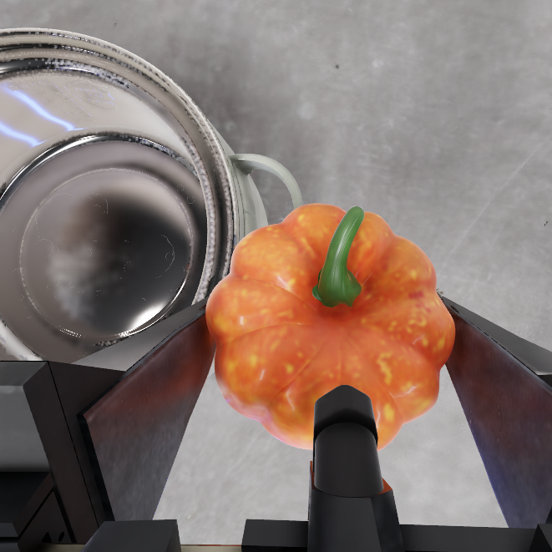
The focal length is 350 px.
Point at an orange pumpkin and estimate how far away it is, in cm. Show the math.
Position in the image: (319, 262)
Edges: (275, 437), (389, 225)
Span in the image = sqrt((389 - 275)^2 + (437 - 225)^2) = 241 px
Real span: about 6.8 cm
Depth = focal length * real span / span in the image = 350 * 6.8 / 241 = 9.9 cm
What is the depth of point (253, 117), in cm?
33.8
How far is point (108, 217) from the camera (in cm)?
27.2
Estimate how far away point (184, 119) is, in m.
0.203
